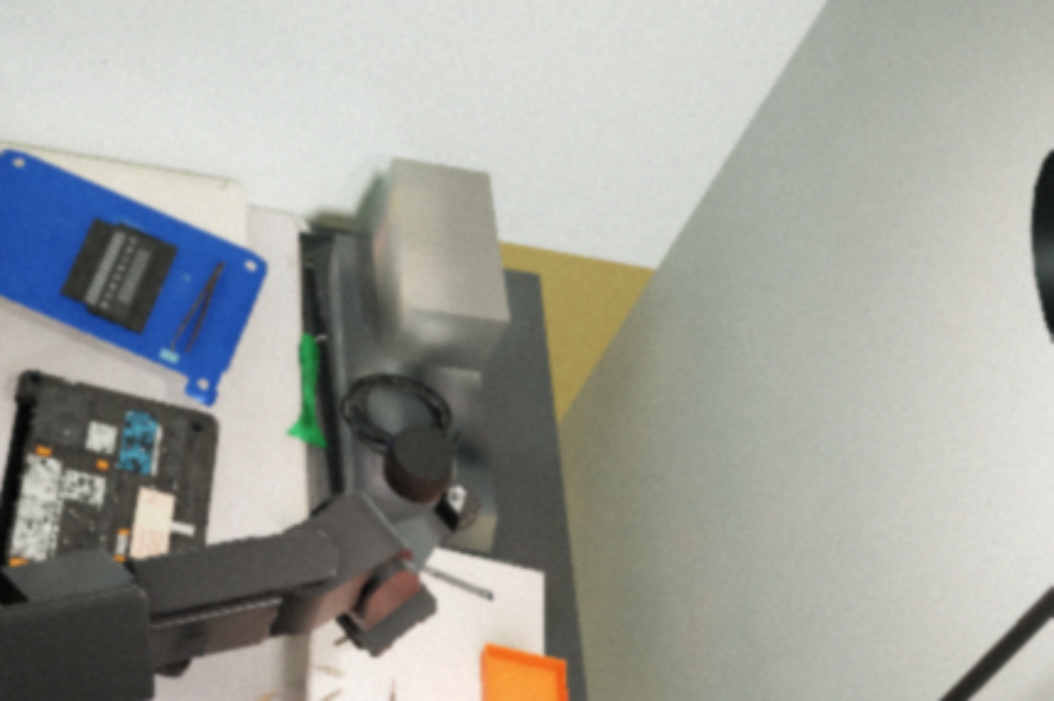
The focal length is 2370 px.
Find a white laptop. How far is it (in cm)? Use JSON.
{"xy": [212, 212], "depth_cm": 218.6}
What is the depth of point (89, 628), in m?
1.57
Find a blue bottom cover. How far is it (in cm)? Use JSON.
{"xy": [15, 243], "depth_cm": 208.9}
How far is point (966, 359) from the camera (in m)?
1.74
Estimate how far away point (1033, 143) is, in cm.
169.2
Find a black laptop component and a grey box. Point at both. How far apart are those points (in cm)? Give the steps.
Black laptop component: pixel (118, 295), depth ~ 208.8 cm
Grey box: pixel (435, 275), depth ~ 207.5 cm
Offset in the image plane ~ 27.8 cm
Depth offset = 208.8 - 207.5 = 1.3 cm
Distance = sqrt(offset in the image plane**2 + depth offset**2) = sqrt(27.8**2 + 1.3**2) = 27.8 cm
